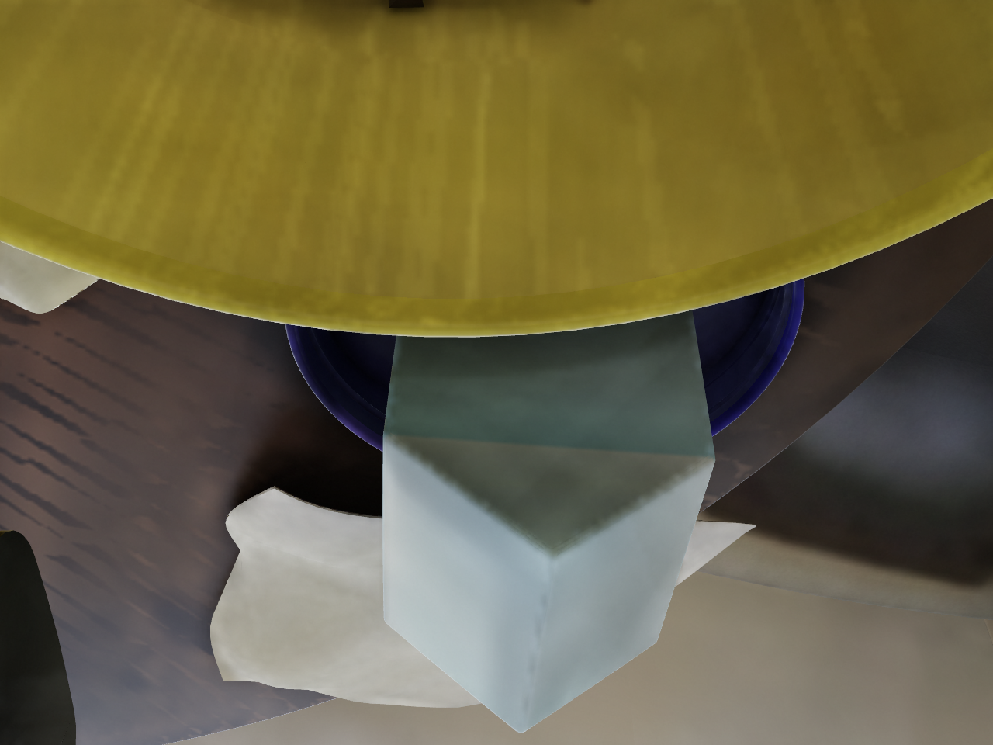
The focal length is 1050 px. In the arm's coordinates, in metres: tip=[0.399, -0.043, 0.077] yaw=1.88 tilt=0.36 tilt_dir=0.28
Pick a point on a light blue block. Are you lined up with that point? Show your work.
Light blue block: pixel (555, 452)
Spot straight below the gripper: (526, 88)
Offset right in the picture ≈ 0.004 m
Offset up in the picture ≈ -0.046 m
Picture right, in the arm's axes = (cos(yaw), sin(yaw)) = (cos(1.88), sin(1.88)) = (-0.304, 0.953)
Picture up, in the arm's axes = (-sin(yaw), cos(yaw)) = (-0.953, -0.304)
Move = offset right · picture right + offset up · picture up = 0.004 · (-0.304, 0.953) + (-0.046) · (-0.953, -0.304) = (0.043, 0.018) m
Target = tip + move = (0.399, -0.043) + (0.043, 0.018) = (0.442, -0.025) m
Length of the move = √(0.043² + 0.018²) = 0.047 m
Lined up (within 0.02 m)? 0.047 ≥ 0.02, so no
